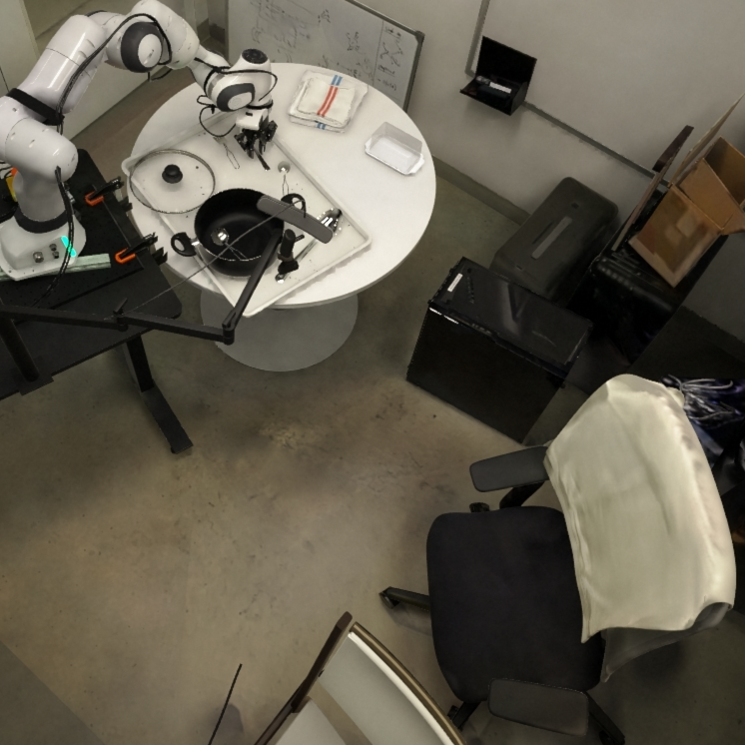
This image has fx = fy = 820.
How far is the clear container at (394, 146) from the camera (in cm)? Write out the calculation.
True size ≈ 16.1 cm
Opposite edges: (372, 134), (419, 160)
Apparent size = √((419 - 372)² + (160 - 134)²) = 54 px
Depth = focal length · true size / apparent size = 820 · 16.1 / 54 = 244.5 cm
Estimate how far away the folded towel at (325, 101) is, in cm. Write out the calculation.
True size ≈ 17.5 cm
Opposite edges: (296, 93), (349, 109)
Apparent size = √((349 - 296)² + (109 - 93)²) = 55 px
Depth = focal length · true size / apparent size = 820 · 17.5 / 55 = 260.9 cm
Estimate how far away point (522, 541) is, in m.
2.223
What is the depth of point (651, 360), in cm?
295.4
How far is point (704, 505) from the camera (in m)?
1.638
